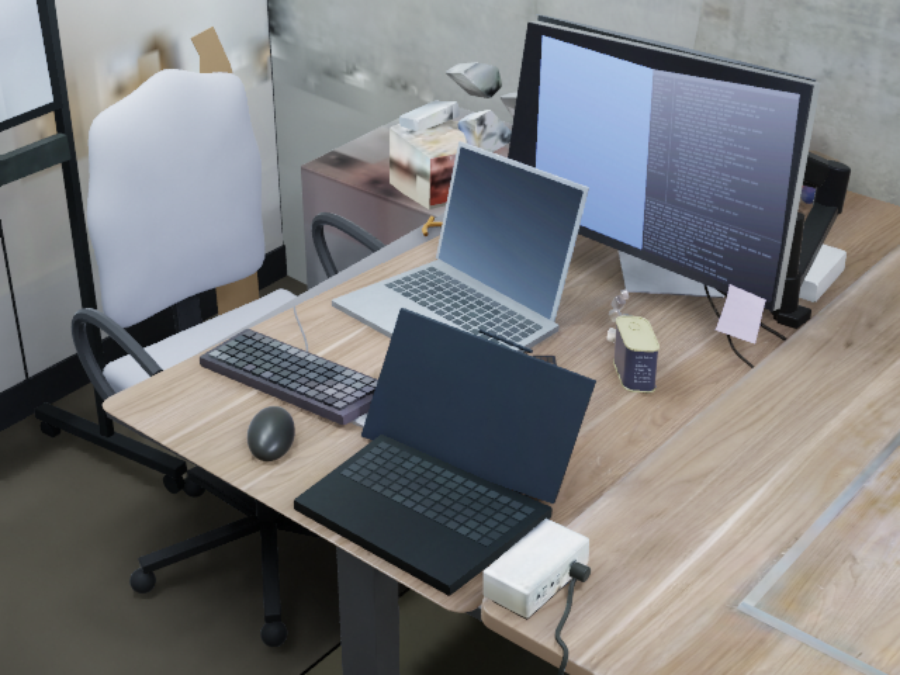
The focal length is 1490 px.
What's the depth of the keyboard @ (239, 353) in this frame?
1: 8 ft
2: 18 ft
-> 1
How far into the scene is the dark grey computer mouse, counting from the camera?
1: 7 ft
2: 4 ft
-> 1
